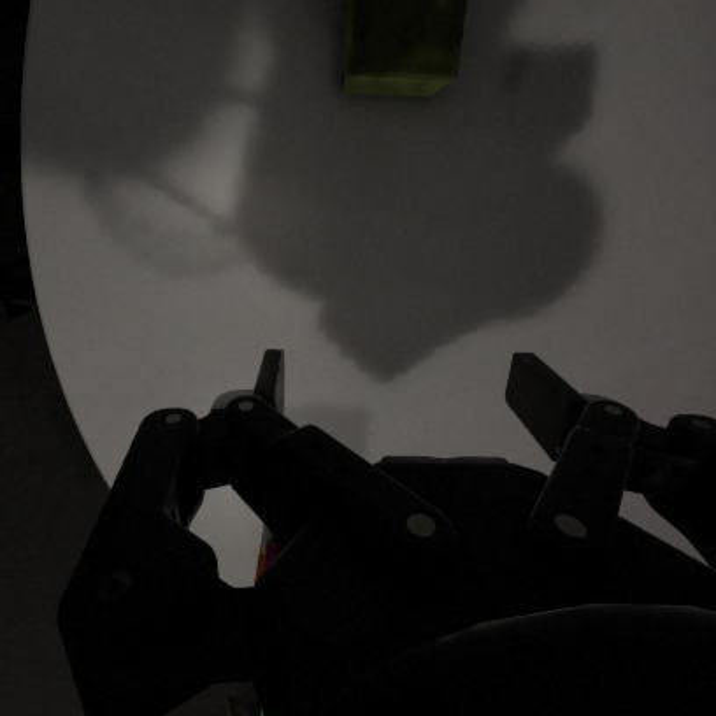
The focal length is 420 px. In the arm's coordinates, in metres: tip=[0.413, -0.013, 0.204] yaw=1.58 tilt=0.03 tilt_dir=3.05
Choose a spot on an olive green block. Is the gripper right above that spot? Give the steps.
Olive green block: pixel (404, 57)
Spot straight below the gripper: (357, 280)
Offset right in the picture ~ 0.011 m
Offset up in the picture ~ 0.124 m
Picture right, in the arm's axes = (cos(yaw), sin(yaw)) = (cos(1.58), sin(1.58)) = (-0.009, 1.000)
Picture up, in the arm's axes = (-sin(yaw), cos(yaw)) = (-1.000, -0.009)
Move = offset right * picture right + offset up * picture up = 0.011 * (-0.009, 1.000) + 0.124 * (-1.000, -0.009) = (-0.124, 0.010) m
Target = tip + move = (0.413, -0.013) + (-0.124, 0.010) = (0.289, -0.003) m
Length of the move = sqrt((-0.124)**2 + 0.010**2) = 0.124 m
Lined up (within 0.02 m)? 0.124 >= 0.02, so no
